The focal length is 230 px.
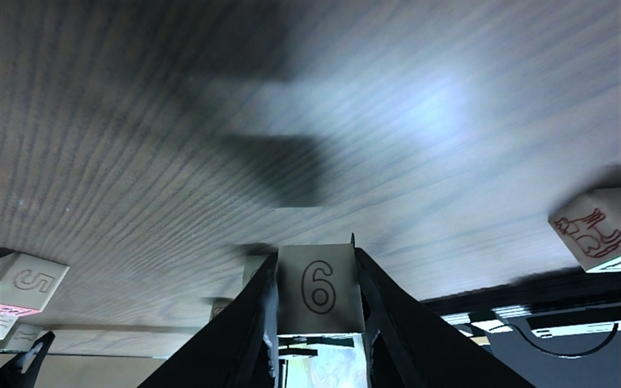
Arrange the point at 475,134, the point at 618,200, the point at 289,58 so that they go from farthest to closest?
the point at 618,200, the point at 475,134, the point at 289,58

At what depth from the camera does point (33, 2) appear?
0.054 m

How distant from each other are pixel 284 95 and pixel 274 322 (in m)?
0.070

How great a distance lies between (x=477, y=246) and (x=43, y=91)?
22.7 cm

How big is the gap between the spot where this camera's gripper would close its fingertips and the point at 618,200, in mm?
143

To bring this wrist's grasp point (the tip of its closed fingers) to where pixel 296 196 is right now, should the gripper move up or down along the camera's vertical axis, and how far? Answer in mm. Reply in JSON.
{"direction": "up", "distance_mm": 27}

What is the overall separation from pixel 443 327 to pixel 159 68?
95mm

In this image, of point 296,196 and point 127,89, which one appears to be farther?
point 296,196

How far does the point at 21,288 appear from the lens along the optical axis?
147 mm

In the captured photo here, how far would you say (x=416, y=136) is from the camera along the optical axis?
0.284 feet

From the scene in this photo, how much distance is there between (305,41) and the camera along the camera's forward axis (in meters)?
0.061

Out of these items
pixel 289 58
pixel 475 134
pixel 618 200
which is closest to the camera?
pixel 289 58

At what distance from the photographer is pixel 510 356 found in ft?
2.816

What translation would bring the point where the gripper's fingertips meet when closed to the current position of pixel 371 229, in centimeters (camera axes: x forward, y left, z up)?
(4.2, -3.4, 0.7)

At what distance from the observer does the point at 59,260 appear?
6.46 inches

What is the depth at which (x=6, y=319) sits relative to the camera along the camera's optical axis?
9.28 inches

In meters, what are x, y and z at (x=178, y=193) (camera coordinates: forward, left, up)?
(0.109, 0.062, 0.000)

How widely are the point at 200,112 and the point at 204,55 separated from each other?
19mm

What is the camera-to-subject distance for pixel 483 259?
7.16 inches

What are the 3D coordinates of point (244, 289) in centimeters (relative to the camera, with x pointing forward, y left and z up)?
(6.5, 1.8, -2.7)

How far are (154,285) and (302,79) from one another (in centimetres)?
23.0

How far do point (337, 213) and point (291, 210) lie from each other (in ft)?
0.081

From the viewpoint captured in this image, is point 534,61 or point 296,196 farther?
point 296,196

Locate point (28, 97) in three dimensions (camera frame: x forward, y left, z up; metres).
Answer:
(0.071, 0.086, 0.029)

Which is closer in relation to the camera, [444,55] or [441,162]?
[444,55]

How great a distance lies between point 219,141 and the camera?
3.40 inches

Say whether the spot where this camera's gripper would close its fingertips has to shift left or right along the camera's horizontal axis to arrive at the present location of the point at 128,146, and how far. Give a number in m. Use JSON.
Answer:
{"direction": "left", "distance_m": 0.070}
